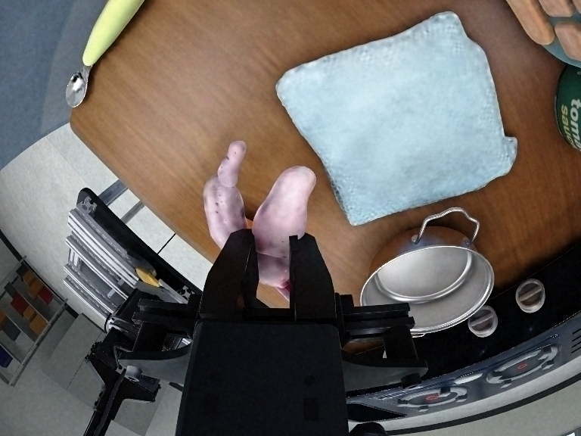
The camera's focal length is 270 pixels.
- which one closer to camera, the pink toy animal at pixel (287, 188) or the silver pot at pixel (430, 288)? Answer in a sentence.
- The closer one is the pink toy animal.
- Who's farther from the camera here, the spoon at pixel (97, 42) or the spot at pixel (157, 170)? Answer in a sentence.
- The more distant is the spot at pixel (157, 170).
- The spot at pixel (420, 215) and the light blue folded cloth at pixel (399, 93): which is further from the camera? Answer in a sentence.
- My answer is the spot at pixel (420, 215).
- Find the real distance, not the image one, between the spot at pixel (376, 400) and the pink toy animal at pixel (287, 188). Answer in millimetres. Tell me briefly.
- approx 269 mm
